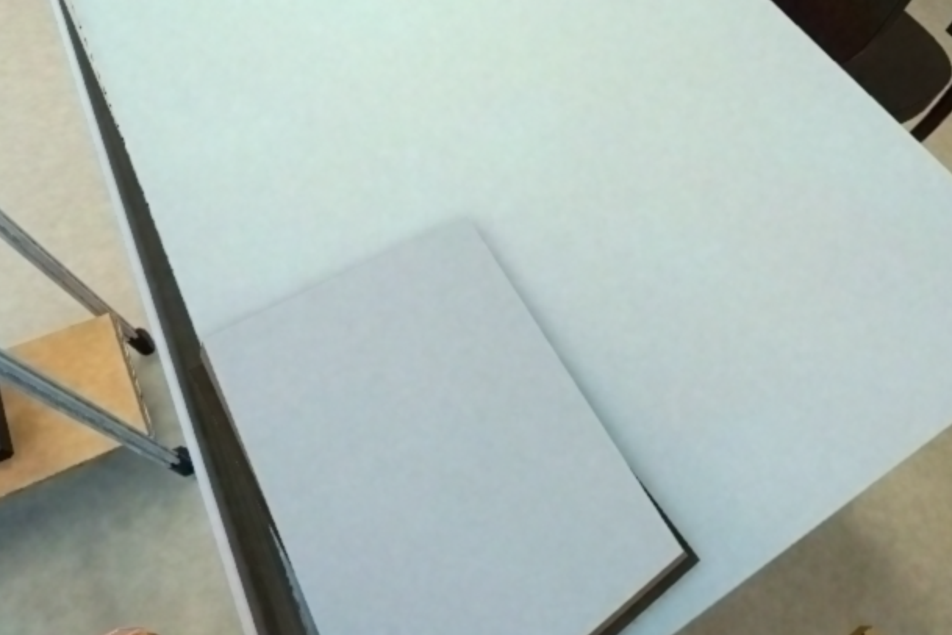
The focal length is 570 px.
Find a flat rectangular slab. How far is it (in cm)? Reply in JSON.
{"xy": [408, 360], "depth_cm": 40.0}
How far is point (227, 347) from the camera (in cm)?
38.6
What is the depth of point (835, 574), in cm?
109.0
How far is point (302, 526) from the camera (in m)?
0.343
